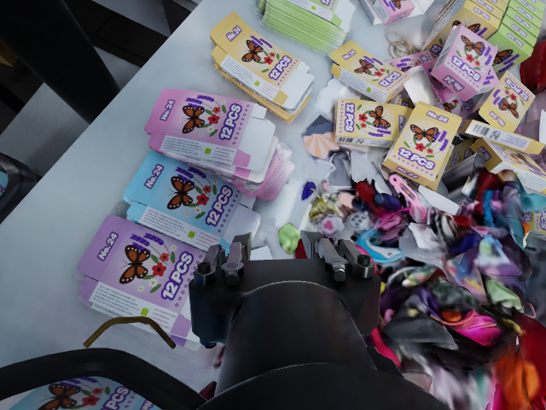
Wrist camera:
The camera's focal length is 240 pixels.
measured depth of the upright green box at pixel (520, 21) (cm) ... 38.1
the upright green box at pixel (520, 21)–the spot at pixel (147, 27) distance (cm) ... 141.3
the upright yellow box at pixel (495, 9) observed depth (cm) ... 37.7
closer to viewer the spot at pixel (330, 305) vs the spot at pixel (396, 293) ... spot at pixel (330, 305)
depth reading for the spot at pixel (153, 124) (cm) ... 28.6
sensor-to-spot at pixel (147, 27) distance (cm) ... 118.8
